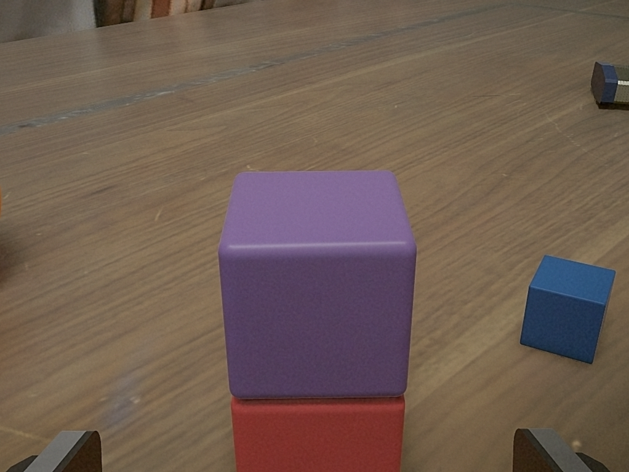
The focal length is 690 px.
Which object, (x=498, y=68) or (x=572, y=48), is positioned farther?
(x=572, y=48)

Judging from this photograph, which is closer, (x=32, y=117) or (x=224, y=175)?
(x=224, y=175)

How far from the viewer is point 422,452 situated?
20.1cm

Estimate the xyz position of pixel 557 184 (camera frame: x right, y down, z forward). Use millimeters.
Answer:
(132, -28, 372)

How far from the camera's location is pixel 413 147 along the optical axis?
0.424 m

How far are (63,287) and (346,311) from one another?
0.576 feet

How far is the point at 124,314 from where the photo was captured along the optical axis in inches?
10.45

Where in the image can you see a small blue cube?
(563, 306)

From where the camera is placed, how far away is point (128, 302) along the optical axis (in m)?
0.273

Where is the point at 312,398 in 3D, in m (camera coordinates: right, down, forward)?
(0.000, 0.038, 0.161)

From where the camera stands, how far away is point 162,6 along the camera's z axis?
83.1cm

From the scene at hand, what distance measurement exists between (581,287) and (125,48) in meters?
0.553

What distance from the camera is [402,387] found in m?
0.157

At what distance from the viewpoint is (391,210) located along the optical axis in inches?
6.03

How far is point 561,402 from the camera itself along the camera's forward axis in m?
0.220

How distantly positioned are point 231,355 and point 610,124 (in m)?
0.391

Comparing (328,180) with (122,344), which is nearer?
(328,180)

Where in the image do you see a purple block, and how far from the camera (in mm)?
(335, 306), 146 mm
